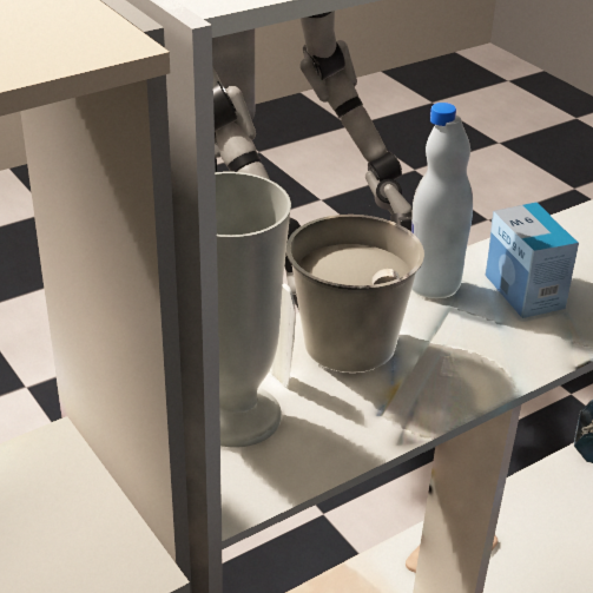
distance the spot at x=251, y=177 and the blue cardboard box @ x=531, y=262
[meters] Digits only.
0.4
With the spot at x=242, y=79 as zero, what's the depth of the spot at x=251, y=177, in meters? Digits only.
-1.2
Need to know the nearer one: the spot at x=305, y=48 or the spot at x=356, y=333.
spot at x=356, y=333
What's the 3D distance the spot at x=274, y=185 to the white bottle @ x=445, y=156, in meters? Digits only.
0.3
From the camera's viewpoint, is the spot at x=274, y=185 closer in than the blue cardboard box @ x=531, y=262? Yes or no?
yes
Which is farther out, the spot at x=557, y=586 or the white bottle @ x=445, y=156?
spot at x=557, y=586
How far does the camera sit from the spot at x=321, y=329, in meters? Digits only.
1.3
